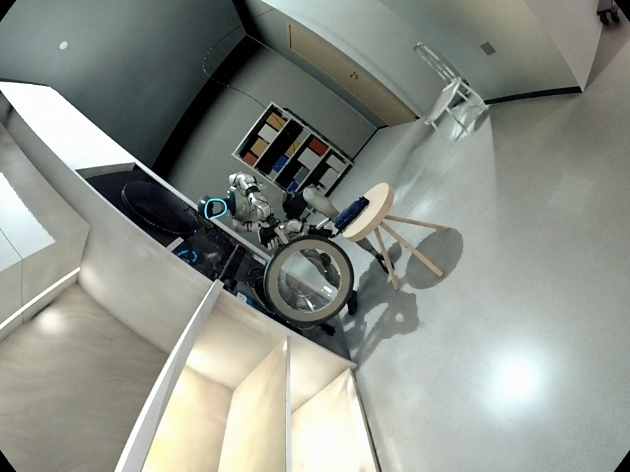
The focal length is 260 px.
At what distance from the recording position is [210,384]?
1195mm

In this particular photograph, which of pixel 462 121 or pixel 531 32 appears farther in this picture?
pixel 462 121

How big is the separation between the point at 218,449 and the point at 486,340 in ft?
4.056

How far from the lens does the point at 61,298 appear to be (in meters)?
0.853

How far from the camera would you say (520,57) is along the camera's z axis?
37.62 inches

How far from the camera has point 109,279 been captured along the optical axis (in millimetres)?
1012

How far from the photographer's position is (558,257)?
2.127 ft

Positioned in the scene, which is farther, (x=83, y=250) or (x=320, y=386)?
(x=320, y=386)

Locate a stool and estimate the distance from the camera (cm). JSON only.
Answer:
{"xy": [379, 193], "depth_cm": 122.6}

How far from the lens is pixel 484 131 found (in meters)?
1.504

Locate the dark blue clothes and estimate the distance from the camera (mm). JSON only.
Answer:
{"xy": [353, 211], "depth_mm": 1279}

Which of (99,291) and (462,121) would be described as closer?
(99,291)

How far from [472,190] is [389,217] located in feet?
1.868

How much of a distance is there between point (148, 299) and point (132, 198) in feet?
1.648

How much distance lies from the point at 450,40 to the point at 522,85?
1.926 ft

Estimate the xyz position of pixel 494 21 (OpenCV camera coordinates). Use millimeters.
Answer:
(1010, -1207, 872)

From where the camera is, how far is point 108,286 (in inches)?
40.19

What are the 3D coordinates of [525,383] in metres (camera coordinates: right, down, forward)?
(0.635, 0.447, 0.522)

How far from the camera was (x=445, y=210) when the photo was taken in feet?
4.770

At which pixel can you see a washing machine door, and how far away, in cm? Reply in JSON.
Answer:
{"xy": [303, 298], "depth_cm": 123.9}

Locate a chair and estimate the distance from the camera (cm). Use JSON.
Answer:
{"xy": [443, 101], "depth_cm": 165.4}

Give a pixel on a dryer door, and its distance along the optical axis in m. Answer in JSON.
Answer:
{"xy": [158, 209], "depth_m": 1.158}
